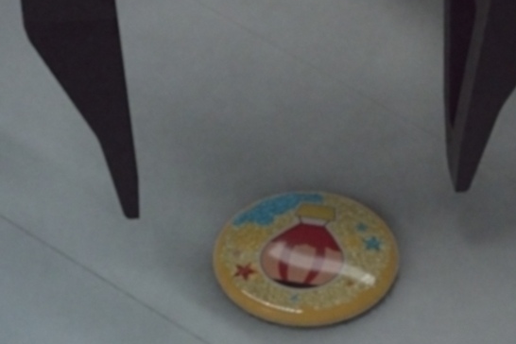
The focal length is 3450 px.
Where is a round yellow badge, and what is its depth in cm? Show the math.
Location: (337, 249)
Endpoints: (213, 258), (397, 258)
Apparent size = 397 - 213 = 184 px
True size ≈ 4.4 cm
Depth = focal length × true size / apparent size = 3450 × 4.4 / 184 = 82.5 cm
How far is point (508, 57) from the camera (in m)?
0.766
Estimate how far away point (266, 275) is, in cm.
81.5
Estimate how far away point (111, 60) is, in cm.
74.8
